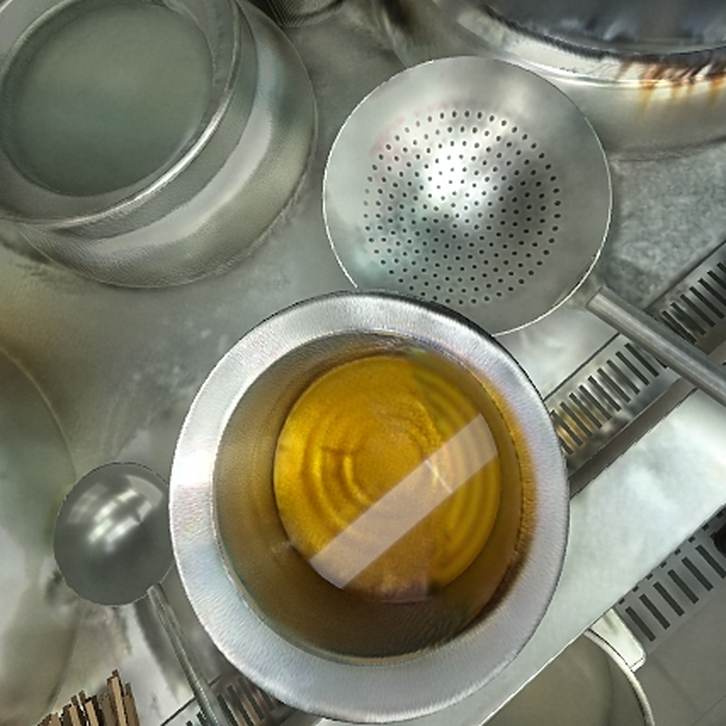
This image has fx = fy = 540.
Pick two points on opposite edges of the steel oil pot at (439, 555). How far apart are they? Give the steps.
Physical size ≈ 27.7 cm
Edge pixels: (168, 506), (569, 506)
Size in the image = 569 - 168 = 401 px
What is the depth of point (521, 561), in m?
0.351
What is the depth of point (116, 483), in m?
0.542
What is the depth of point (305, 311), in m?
0.411
